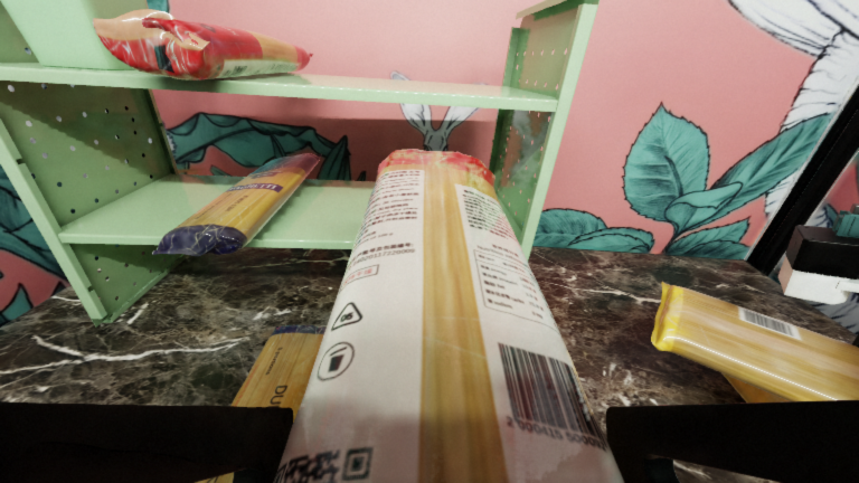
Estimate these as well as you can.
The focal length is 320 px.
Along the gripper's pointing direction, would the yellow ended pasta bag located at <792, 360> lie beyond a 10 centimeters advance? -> yes
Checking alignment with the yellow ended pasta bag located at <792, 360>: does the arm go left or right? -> right
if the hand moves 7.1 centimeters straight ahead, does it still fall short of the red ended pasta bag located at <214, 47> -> yes
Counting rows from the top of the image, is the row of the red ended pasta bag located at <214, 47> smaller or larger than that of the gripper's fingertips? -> smaller
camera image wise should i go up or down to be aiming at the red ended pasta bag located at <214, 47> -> up
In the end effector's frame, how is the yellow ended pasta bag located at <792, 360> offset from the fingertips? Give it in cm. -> right by 27.0 centimeters, down by 1.8 centimeters and forward by 16.7 centimeters
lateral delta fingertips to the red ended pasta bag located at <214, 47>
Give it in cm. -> left by 16.4 centimeters
